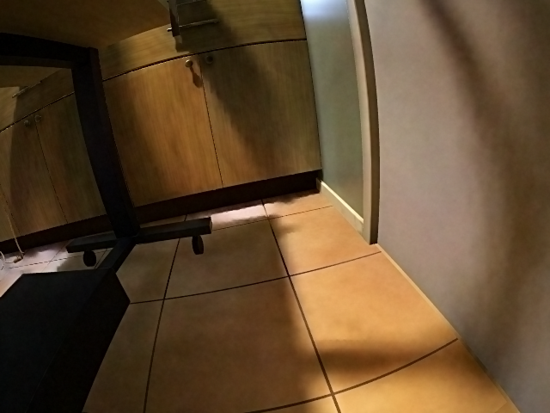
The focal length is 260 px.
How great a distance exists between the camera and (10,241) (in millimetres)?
1001

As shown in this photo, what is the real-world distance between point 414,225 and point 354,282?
0.209 metres

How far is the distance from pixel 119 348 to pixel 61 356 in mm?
297

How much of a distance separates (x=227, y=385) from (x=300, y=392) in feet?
0.456

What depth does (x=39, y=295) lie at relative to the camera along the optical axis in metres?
0.351

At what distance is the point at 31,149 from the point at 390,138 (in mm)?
1420

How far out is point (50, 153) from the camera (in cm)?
83.8

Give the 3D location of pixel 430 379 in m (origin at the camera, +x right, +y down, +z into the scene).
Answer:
(0.284, 0.314, 0.342)

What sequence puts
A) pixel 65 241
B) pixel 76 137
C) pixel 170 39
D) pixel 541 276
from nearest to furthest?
1. pixel 541 276
2. pixel 170 39
3. pixel 76 137
4. pixel 65 241

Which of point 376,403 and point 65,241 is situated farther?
point 65,241

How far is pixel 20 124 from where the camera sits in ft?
2.436

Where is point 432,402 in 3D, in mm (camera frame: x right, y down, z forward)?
(271, 336, 299)

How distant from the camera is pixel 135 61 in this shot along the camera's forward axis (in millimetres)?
792

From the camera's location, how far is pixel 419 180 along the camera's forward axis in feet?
1.637

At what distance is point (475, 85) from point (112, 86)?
1118 millimetres

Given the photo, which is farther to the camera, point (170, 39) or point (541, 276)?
point (170, 39)

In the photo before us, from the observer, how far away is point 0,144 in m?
0.739

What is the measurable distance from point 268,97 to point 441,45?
2.354 ft

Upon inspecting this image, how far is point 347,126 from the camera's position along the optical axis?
2.528 feet

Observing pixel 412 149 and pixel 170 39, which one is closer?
pixel 412 149

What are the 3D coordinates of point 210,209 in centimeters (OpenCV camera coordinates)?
(-30.0, 1.4, 118.0)

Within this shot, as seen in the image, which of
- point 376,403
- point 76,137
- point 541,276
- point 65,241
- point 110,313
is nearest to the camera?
point 541,276

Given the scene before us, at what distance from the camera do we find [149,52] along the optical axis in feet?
2.594
